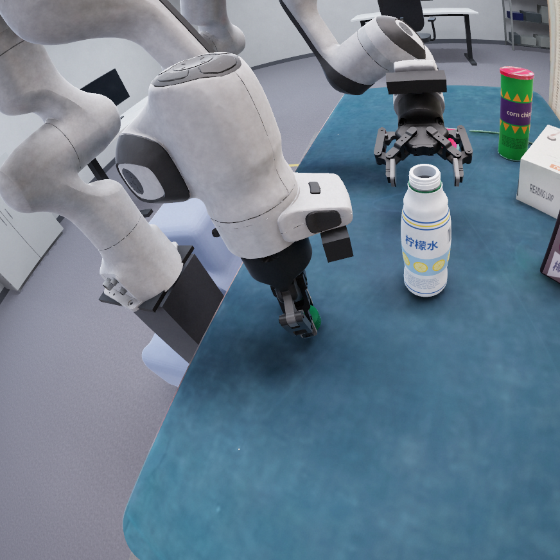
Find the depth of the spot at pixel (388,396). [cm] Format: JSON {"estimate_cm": 36.4}
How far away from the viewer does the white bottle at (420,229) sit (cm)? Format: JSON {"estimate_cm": 34.5}
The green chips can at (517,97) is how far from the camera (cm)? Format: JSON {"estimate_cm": 45.4}
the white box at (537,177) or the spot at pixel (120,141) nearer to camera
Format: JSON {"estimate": "spot at pixel (120,141)"}
